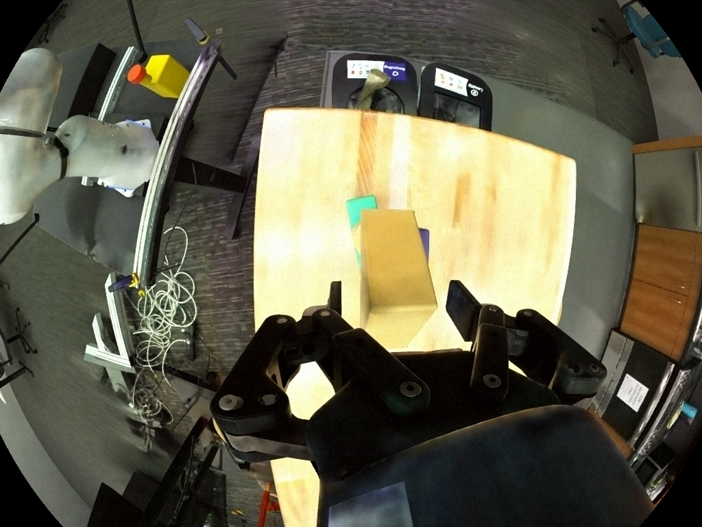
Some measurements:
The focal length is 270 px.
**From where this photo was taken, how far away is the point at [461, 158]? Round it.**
39 cm

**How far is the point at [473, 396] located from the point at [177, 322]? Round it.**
180 cm

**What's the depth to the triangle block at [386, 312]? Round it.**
14 cm

